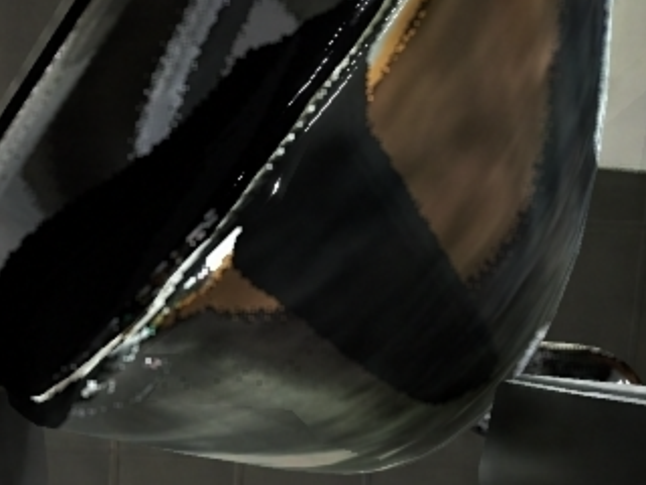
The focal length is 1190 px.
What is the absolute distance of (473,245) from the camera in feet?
0.225

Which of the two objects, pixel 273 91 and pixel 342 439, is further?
pixel 342 439

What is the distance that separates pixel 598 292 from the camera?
458 millimetres

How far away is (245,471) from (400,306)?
1.332 feet

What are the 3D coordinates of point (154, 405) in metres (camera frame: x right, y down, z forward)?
(-0.009, 0.008, 0.061)

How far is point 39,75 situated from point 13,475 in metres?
0.036

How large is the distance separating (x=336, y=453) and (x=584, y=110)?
3.1cm

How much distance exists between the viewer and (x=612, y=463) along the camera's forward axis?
0.071 m

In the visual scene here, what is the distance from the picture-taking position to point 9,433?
0.255 ft

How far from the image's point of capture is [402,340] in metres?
0.071

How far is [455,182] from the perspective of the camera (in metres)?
0.061

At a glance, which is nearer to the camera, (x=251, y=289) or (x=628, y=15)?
(x=251, y=289)

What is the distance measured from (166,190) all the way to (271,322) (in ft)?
0.036

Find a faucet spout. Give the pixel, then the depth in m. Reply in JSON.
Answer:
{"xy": [243, 275], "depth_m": 0.052}

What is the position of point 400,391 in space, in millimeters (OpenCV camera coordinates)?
(5, 10, 79)

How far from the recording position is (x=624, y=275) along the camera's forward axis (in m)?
0.458

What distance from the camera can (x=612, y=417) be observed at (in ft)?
0.234
